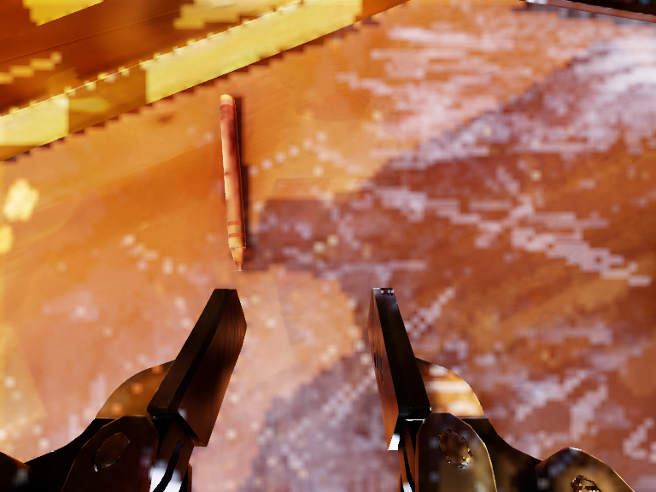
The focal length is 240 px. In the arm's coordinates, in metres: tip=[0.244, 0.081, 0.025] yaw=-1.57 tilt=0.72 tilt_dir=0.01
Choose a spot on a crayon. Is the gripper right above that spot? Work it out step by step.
Crayon: at (237, 208)
Spot straight below the gripper: (312, 295)
Gap right in the picture: about -0.037 m
Gap up in the picture: about 0.043 m
Picture right, in the arm's axes = (cos(yaw), sin(yaw)) = (cos(-1.57), sin(-1.57)) = (0.001, -1.000)
Picture up, in the arm's axes = (-sin(yaw), cos(yaw)) = (1.000, 0.001)
Move = gap right * picture right + gap up * picture up = -0.037 * (0.001, -1.000) + 0.043 * (1.000, 0.001) = (0.043, 0.037) m
Goal = tip + move = (0.244, 0.081) + (0.043, 0.037) = (0.287, 0.118) m
Length of the move = sqrt(0.043^2 + 0.037^2) = 0.057 m
Lined up (within 0.02 m)? 0.057 >= 0.02, so no
